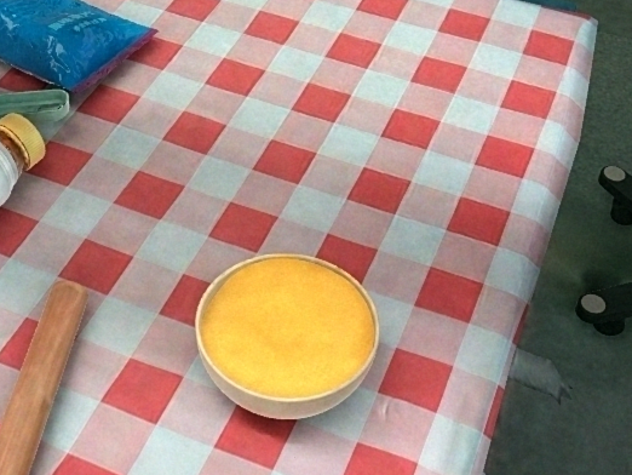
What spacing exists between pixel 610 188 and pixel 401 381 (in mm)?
1250

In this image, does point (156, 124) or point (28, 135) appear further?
point (156, 124)

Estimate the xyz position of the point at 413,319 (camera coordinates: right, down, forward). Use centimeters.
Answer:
(6.8, 5.7, 71.6)

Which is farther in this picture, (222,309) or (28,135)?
(28,135)

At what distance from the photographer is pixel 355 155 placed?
82.8cm

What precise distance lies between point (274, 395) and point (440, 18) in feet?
1.596

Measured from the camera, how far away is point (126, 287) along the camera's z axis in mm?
719

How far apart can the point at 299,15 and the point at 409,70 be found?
125 millimetres

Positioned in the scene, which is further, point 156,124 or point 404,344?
point 156,124

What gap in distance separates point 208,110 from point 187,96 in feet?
0.087

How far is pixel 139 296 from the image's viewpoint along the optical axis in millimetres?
715

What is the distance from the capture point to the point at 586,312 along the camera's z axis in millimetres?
1615

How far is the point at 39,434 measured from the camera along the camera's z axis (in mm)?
616

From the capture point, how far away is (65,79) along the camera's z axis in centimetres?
82.7

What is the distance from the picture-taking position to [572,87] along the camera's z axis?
0.909 m

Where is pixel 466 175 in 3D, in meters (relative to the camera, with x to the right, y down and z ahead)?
(0.121, -0.050, 0.821)

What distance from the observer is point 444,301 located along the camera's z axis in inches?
28.67

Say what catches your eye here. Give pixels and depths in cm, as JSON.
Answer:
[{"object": "brown wooden rolling pin", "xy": [65, 298], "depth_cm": 67.5}, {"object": "blue snack bag", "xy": [28, 16], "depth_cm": 85.7}]
